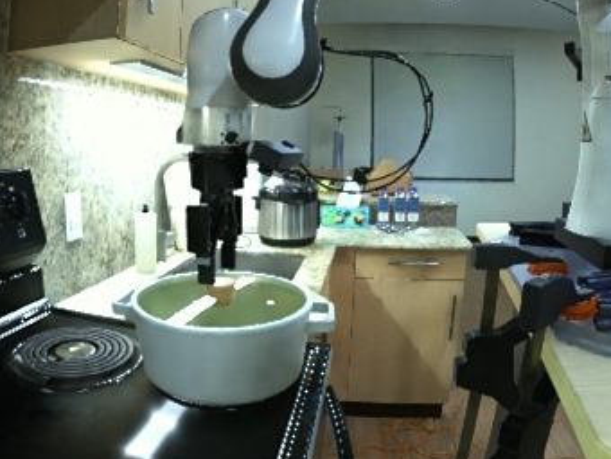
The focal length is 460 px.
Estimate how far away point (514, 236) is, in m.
0.592
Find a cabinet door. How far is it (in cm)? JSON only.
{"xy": [401, 353], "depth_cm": 181.9}
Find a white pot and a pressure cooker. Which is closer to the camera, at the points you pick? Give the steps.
White pot: pixel (250, 371), depth ≈ 50.6 cm
Pressure cooker: pixel (281, 204), depth ≈ 173.3 cm
Comparison: 50.6 < 173.3
Answer: white pot
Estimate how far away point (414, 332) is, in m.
1.805
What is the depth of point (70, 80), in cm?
108.4
